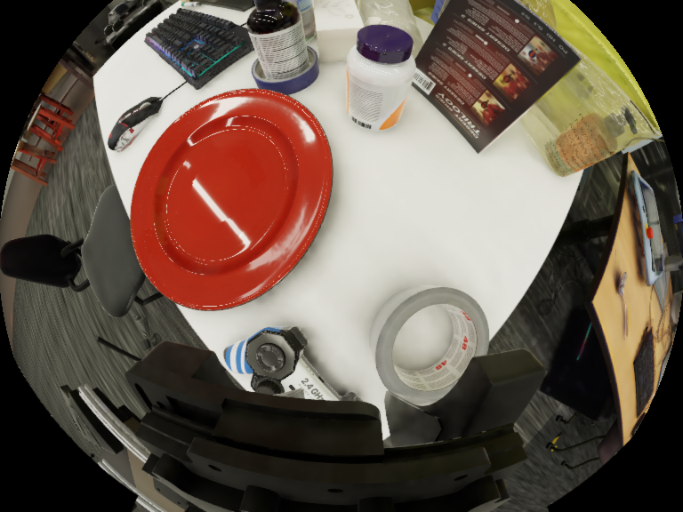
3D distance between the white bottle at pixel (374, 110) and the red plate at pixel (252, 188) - 14.7 cm.
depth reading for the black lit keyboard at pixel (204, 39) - 23.1 cm.
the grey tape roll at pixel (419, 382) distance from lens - 18.5 cm.
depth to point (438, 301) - 17.4 cm.
